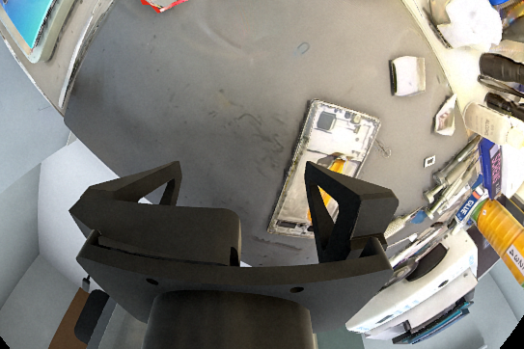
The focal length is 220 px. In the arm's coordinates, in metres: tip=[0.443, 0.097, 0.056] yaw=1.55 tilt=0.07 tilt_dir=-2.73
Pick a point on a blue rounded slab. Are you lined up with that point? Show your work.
Blue rounded slab: pixel (37, 25)
Where the gripper would land: (247, 138)
Gap right in the image ≈ -0.218 m
Gap up in the image ≈ 0.143 m
Image right, in the arm's axes = (cos(yaw), sin(yaw)) = (cos(1.55), sin(1.55)) = (0.021, 1.000)
Image up, in the arm's axes = (-sin(yaw), cos(yaw)) = (-1.000, 0.021)
Move = gap right × image right + gap up × image up = -0.218 × (0.021, 1.000) + 0.143 × (-1.000, 0.021) = (-0.148, -0.215) m
New position = tip + move = (0.443, 0.097) + (-0.148, -0.215) = (0.295, -0.118) m
Length of the move = √((-0.148)² + (-0.215)²) = 0.261 m
Lined up (within 0.02 m)? 0.261 ≥ 0.02, so no
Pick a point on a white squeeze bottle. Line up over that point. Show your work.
White squeeze bottle: pixel (482, 121)
Where the gripper would land: (247, 138)
Gap right in the image ≈ 0.270 m
Gap up in the image ≈ 0.040 m
Image right, in the arm's axes = (cos(yaw), sin(yaw)) = (cos(1.55), sin(1.55)) = (0.021, 1.000)
Image up, in the arm's axes = (-sin(yaw), cos(yaw)) = (-1.000, 0.021)
Move = gap right × image right + gap up × image up = 0.270 × (0.021, 1.000) + 0.040 × (-1.000, 0.021) = (-0.034, 0.271) m
New position = tip + move = (0.443, 0.097) + (-0.034, 0.271) = (0.409, 0.368) m
Length of the move = √((-0.034)² + 0.271²) = 0.273 m
Lined up already (within 0.02 m)? 0.273 ≥ 0.02, so no
